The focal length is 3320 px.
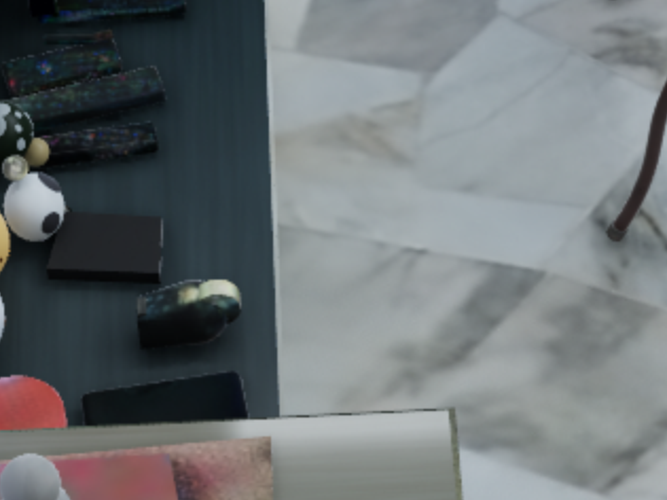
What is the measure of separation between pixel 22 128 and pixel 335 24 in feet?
3.615

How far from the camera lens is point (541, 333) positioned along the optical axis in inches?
172.60

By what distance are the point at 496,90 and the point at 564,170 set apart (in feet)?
0.600

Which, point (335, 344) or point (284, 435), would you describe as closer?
point (284, 435)

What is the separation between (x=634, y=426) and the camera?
14.016 feet

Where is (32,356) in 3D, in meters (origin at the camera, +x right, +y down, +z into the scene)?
(-0.328, 0.117, 3.621)

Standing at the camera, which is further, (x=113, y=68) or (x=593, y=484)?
(x=593, y=484)

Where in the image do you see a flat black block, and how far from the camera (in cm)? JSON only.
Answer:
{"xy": [132, 244], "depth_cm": 370.4}

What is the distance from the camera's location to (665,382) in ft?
14.176

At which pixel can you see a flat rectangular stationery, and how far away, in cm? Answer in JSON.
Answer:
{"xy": [217, 490], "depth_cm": 305.3}

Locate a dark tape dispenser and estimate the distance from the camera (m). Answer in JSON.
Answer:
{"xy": [204, 304], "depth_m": 3.590}

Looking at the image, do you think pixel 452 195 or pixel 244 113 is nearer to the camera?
pixel 244 113

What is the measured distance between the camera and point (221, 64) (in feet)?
12.862

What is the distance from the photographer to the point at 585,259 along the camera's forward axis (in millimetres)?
4471

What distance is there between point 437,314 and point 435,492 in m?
1.371

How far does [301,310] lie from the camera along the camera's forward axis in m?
4.425

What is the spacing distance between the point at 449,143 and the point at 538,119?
0.132 meters

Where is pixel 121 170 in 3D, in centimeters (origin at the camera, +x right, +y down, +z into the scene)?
(-24.3, -9.1, 380.8)

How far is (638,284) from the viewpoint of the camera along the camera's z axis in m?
4.437

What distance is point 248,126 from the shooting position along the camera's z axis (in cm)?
385.0
